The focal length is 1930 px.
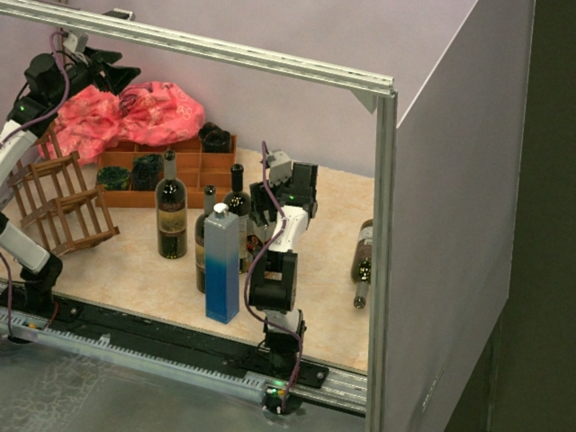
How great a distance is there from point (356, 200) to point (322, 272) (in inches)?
11.95

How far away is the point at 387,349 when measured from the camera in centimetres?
386.9

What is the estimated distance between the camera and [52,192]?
486.6 centimetres

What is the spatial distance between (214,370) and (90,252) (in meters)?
0.534

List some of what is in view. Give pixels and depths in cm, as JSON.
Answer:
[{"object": "dark green wine bottle", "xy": [170, 242], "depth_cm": 461.4}, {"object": "brown wooden wine rack", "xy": [49, 209], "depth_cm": 447.1}, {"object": "blue square bottle", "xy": [219, 232], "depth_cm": 430.5}]

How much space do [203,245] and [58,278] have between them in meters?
0.388

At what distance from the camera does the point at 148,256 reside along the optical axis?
15.298ft

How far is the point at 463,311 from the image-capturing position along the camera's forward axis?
14.817ft

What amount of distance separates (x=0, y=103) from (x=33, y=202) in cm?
30.7

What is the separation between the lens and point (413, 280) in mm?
3947

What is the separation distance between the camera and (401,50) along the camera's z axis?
15.422ft

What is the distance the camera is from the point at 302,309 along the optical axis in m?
4.509

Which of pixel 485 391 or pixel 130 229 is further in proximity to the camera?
pixel 485 391

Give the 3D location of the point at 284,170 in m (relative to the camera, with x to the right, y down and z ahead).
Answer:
(-0.007, -0.102, 4.328)

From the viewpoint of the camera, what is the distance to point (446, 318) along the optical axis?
4.347 metres

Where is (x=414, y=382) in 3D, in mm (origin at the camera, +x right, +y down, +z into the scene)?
(274, 362, 4175)

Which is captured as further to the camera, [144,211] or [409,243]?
[144,211]

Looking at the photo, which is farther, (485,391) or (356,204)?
(485,391)
